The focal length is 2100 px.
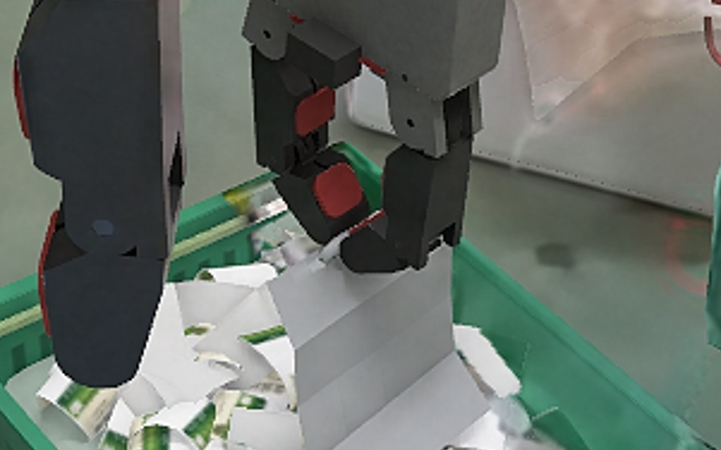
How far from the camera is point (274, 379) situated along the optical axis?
1.528m

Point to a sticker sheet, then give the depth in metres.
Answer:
(406, 393), 1.458 metres

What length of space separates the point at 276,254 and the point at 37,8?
1.135 meters

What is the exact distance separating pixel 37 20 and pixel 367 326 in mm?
868

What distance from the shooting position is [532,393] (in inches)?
62.40

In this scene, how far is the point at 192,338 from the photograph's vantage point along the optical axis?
153.9 centimetres

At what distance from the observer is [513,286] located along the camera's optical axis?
1.578m

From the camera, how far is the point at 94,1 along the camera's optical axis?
0.528m

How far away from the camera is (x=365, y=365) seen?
4.642 ft

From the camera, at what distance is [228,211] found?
163.6cm

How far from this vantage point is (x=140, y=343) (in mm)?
608

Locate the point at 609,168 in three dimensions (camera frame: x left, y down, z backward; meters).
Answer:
(-0.241, -0.055, -2.040)

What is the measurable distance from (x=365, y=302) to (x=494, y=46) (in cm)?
24.3

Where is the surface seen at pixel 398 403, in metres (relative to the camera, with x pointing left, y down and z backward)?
(-0.026, 0.123, -1.452)
